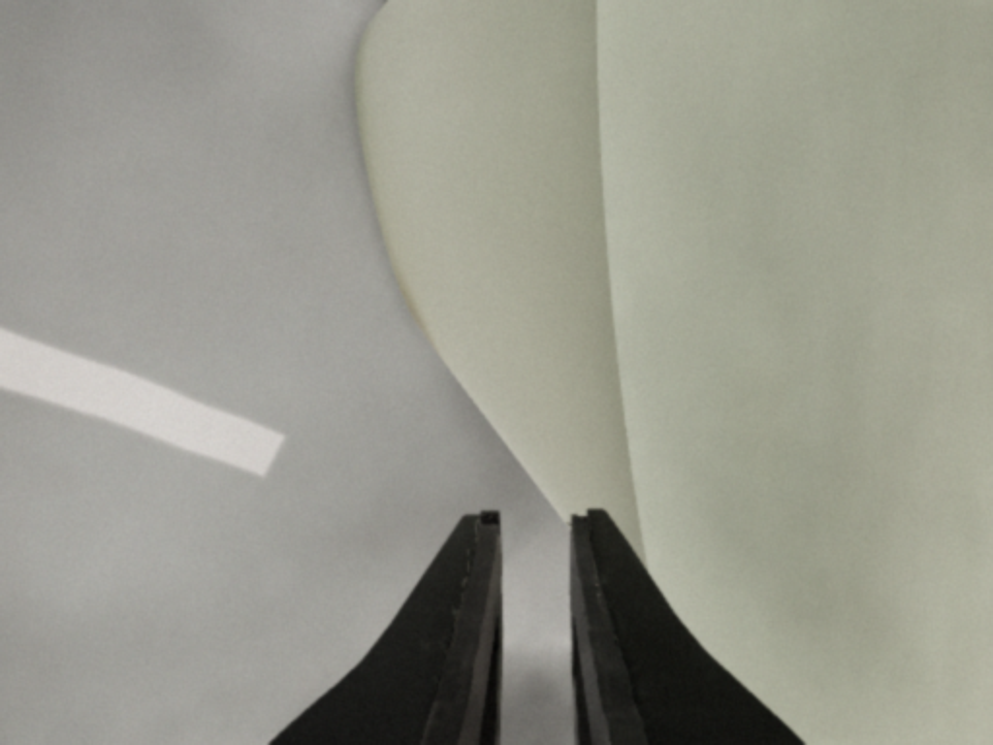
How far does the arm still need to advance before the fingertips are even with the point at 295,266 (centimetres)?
32.7 cm

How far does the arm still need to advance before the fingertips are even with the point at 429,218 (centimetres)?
20.4 cm

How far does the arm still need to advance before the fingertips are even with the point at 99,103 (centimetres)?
31.2 cm

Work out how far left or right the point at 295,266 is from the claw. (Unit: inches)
5.8 in left

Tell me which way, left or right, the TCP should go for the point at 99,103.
Left

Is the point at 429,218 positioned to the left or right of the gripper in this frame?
Left

